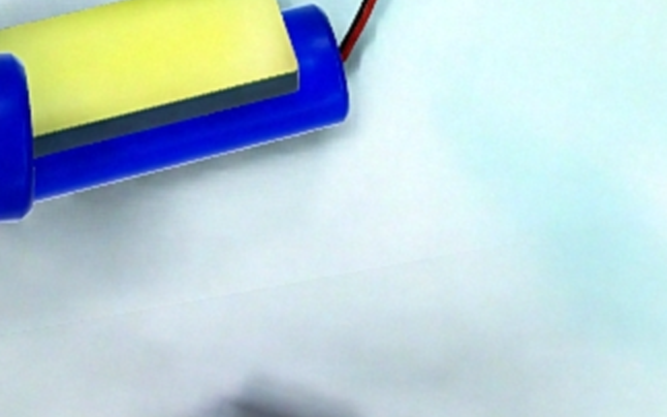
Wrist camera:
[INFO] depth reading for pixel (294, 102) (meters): 0.23
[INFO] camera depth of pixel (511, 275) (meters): 0.25
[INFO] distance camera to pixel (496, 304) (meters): 0.25
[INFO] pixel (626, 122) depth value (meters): 0.25
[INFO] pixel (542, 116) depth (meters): 0.25
